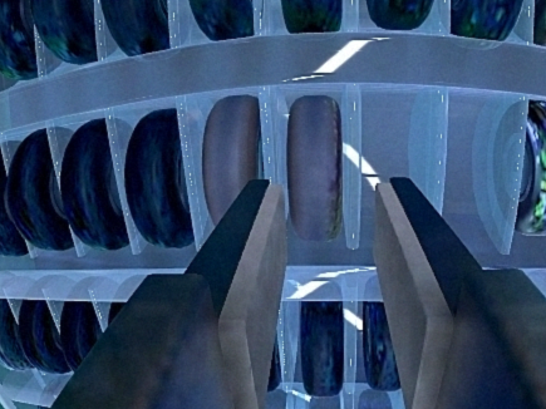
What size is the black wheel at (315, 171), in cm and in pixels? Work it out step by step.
Physical span ~ 4.0 cm
Endpoints: (315, 95), (315, 241)
Span in the image = 241 - 95 = 146 px
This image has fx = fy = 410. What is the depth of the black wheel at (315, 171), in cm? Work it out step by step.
Depth = focal length * physical span / span in the image = 410 * 4.0 / 146 = 11.2 cm
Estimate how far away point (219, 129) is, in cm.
9.9
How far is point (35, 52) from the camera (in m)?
0.10
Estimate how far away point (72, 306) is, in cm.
13.4
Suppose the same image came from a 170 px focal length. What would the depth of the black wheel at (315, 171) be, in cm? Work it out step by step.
Depth = focal length * physical span / span in the image = 170 * 4.0 / 146 = 4.7 cm
